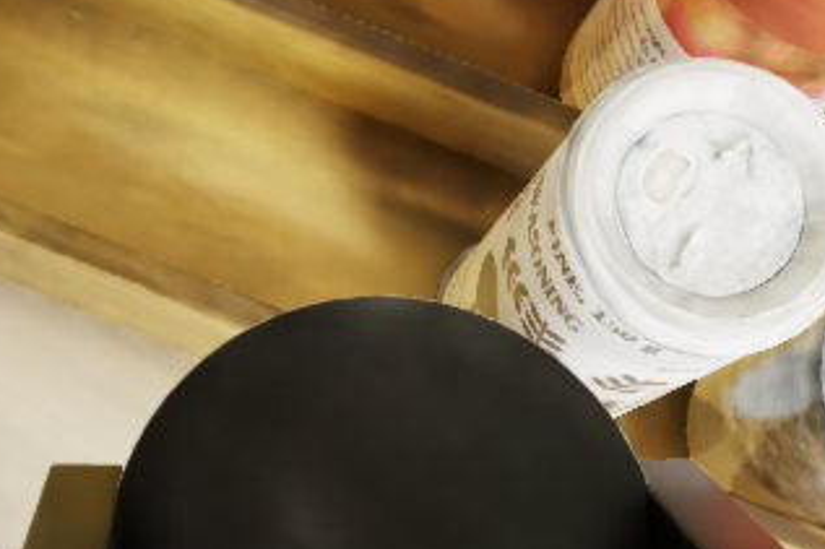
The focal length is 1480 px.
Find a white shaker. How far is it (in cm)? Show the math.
Pixel: (657, 186)
Endpoints: (559, 146), (785, 339)
Span in the image = √((785 − 559)² + (339 − 146)²) = 297 px
True span ≈ 4.7 cm
Depth = focal length × true span / span in the image = 1480 × 4.7 / 297 = 23.4 cm
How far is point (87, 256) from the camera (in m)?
0.298
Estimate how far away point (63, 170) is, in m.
0.345
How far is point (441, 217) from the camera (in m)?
0.346
